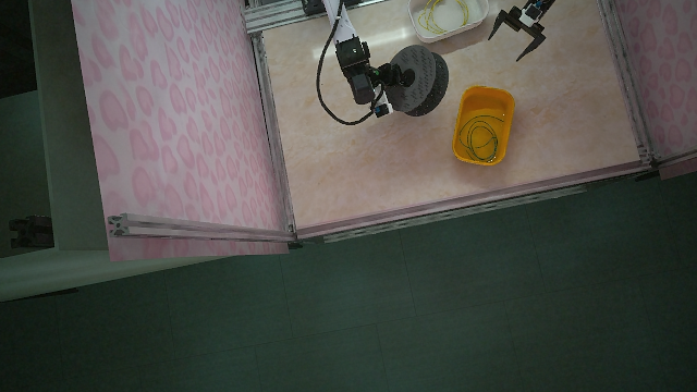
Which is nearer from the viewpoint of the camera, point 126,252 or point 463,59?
point 126,252

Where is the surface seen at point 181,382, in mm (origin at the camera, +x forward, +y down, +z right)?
(2331, 913, -818)

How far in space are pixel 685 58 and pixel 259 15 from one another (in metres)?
1.317

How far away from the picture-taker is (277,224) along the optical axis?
5.142ft

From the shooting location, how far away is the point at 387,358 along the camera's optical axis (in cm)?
223.1

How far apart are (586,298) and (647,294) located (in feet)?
0.858

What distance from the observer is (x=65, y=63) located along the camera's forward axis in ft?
2.549

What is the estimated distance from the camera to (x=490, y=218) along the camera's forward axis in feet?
7.373

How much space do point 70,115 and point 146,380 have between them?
1.980 metres

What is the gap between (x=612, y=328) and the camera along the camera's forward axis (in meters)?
2.133

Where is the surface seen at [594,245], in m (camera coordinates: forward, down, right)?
(2.180, 0.227, 1.123)

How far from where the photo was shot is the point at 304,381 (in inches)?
89.12

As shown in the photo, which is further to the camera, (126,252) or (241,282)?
(241,282)

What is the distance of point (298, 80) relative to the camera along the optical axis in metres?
1.633

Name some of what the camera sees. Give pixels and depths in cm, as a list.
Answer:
- orange bin (485, 102): 154.7 cm

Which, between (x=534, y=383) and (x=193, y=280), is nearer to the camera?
(x=534, y=383)

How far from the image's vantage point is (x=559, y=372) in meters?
2.138

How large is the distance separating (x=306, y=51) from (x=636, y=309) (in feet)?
5.957
